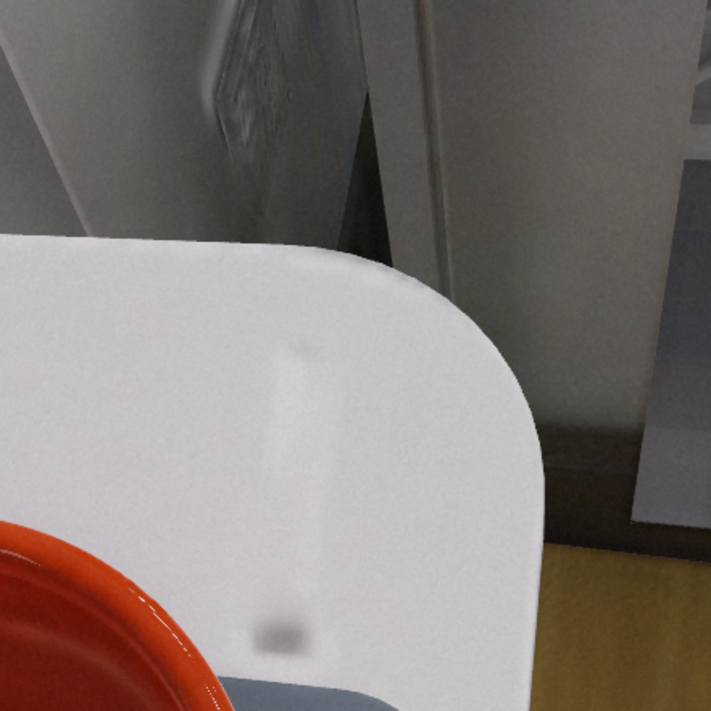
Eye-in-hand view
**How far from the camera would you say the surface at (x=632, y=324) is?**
789 mm

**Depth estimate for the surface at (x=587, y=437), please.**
903 mm

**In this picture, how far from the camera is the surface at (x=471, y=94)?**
652 mm

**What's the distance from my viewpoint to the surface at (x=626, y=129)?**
657 mm

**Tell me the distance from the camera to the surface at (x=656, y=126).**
652 mm

